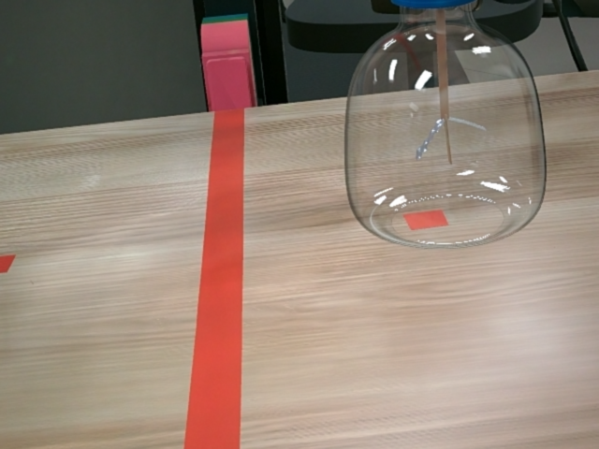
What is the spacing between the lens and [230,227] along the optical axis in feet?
1.854

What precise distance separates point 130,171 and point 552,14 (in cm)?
161.3

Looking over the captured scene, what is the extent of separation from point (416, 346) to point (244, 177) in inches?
8.41

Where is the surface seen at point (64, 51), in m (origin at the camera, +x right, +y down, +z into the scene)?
(-0.284, -0.209, 1.335)

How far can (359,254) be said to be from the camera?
0.523m

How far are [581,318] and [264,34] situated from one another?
40.5cm

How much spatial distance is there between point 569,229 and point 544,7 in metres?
1.674

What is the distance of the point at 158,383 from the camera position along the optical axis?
1.434 ft

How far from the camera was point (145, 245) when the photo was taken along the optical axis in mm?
556

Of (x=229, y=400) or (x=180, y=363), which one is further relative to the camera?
(x=180, y=363)

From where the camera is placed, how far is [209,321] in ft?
1.569

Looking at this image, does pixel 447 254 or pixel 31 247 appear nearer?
pixel 447 254

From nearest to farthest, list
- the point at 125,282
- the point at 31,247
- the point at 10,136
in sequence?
the point at 125,282 < the point at 31,247 < the point at 10,136

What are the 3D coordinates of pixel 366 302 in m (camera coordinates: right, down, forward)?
(0.029, 0.034, 0.480)

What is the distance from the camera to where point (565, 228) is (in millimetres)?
526

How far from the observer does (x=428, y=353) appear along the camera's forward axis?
437 millimetres

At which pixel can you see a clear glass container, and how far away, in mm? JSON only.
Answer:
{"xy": [440, 108], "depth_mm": 477}

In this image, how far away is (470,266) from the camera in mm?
501
